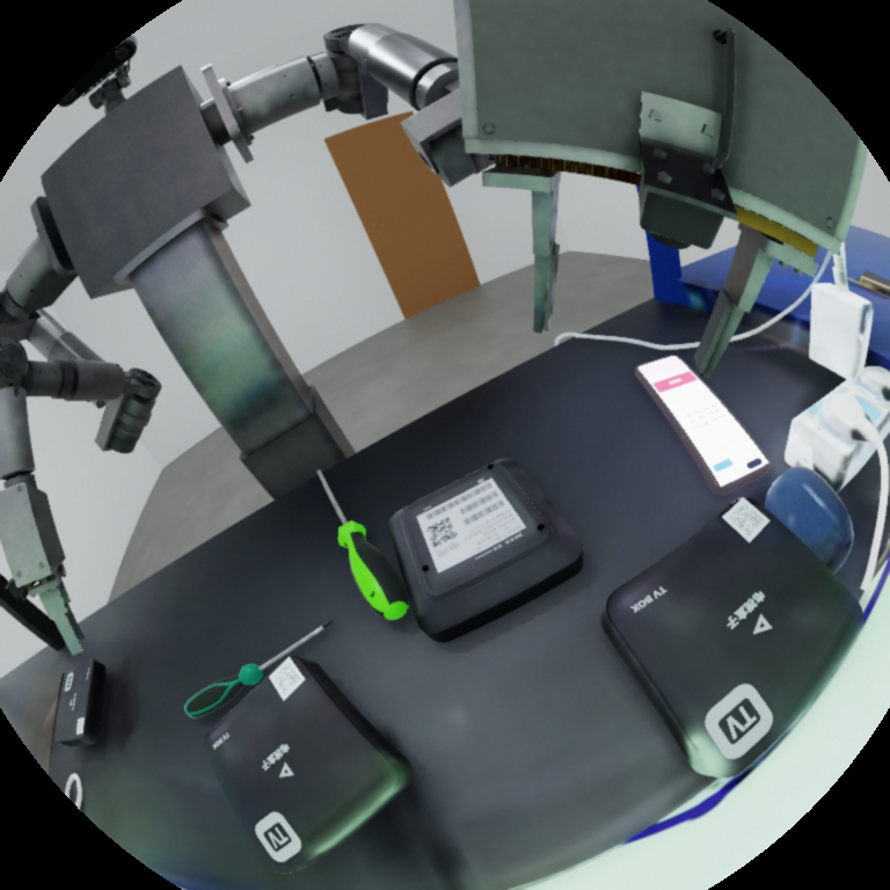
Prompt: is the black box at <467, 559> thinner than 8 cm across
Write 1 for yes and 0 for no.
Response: 0

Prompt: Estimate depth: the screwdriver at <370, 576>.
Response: Around 21.9 cm.

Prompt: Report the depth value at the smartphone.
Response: Around 20.9 cm.

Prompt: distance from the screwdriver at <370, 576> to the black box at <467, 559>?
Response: Around 6.8 cm.

